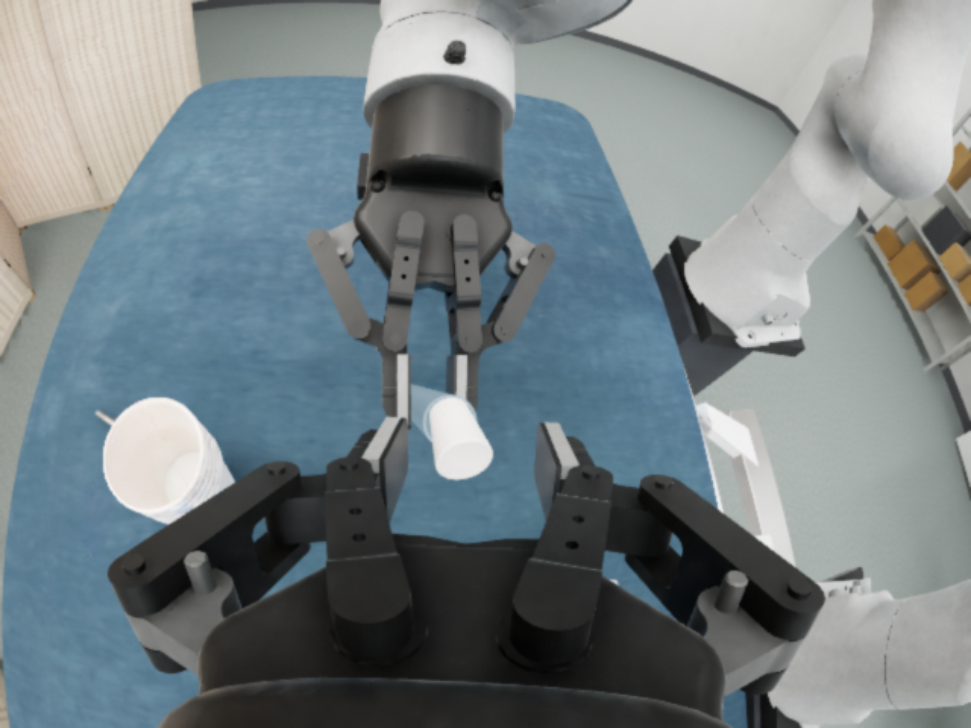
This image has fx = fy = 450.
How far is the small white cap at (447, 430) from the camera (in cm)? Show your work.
True size ≈ 3.0 cm
Opposite edges: (433, 405), (474, 476)
Size in pixels = sqrt((474 - 433)^2 + (476 - 405)^2) = 82 px
Distance = focal length * true size / size in pixels = 450 * 3.0 / 82 = 16.5 cm
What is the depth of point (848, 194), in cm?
36.5
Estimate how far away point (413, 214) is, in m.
0.211
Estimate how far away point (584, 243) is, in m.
0.574
